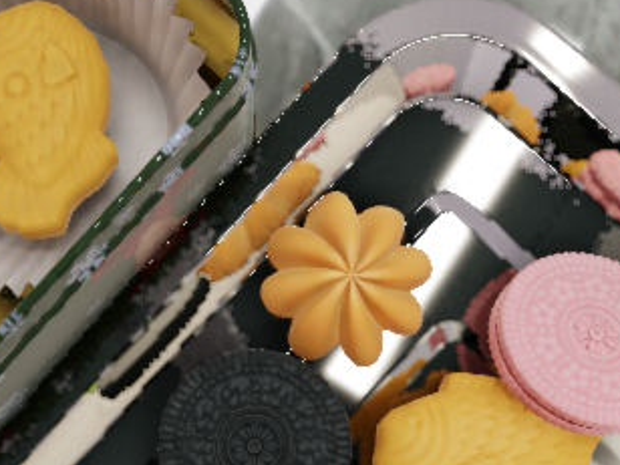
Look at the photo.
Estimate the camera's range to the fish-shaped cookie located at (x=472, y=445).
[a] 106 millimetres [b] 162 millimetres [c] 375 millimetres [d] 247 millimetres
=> b
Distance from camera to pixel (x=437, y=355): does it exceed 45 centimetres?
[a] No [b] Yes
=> a
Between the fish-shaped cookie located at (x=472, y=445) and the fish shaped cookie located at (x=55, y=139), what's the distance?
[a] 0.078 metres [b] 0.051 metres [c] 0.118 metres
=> c
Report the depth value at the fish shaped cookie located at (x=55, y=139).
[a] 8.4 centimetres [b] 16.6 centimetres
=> b
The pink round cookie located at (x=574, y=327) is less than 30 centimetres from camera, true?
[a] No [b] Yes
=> b
